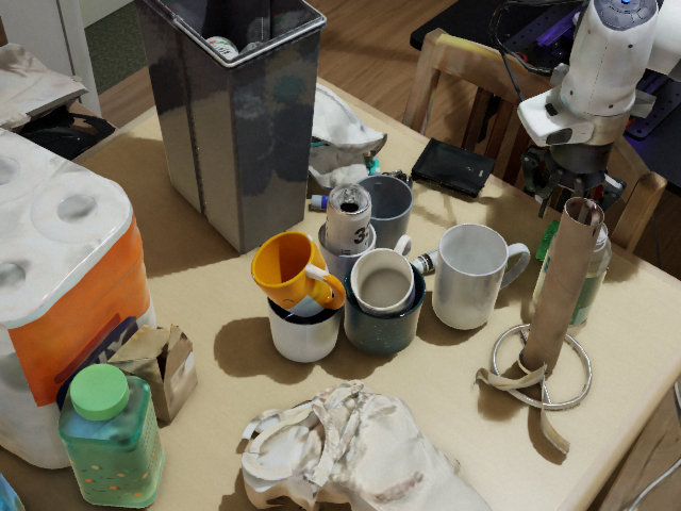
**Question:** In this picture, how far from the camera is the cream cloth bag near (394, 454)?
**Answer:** I'd say 101 cm.

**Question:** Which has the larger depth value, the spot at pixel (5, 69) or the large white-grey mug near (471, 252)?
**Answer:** The spot at pixel (5, 69) is farther.

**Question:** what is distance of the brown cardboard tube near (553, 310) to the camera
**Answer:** Estimated at 112 cm.

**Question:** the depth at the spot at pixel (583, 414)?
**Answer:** Estimated at 119 cm.

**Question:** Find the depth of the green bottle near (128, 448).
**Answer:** It's roughly 99 cm from the lens.

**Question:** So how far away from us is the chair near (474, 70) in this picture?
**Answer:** About 153 cm from the camera.

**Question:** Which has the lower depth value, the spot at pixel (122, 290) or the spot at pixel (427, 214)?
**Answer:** The nearer one is the spot at pixel (122, 290).

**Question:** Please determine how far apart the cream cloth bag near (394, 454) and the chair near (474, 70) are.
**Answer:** Approximately 74 cm.

